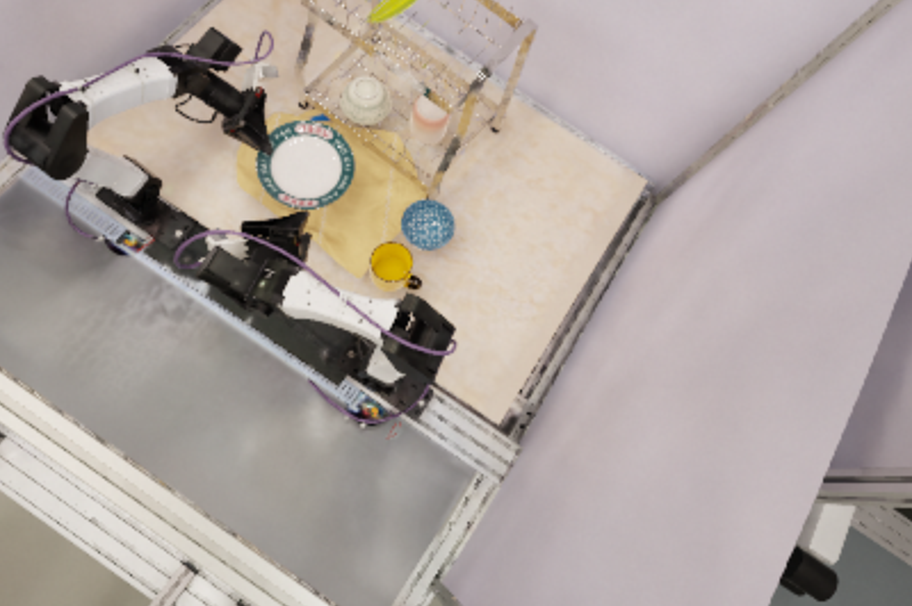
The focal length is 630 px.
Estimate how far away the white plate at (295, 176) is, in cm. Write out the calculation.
Real span ~ 19.6 cm
Opposite edges: (255, 165), (355, 165)
Span in pixels = 355 - 255 = 100 px
Depth = focal length * real span / span in pixels = 630 * 19.6 / 100 = 123.5 cm
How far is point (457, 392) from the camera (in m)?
1.328
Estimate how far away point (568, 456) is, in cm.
100.0
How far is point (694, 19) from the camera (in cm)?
119.8
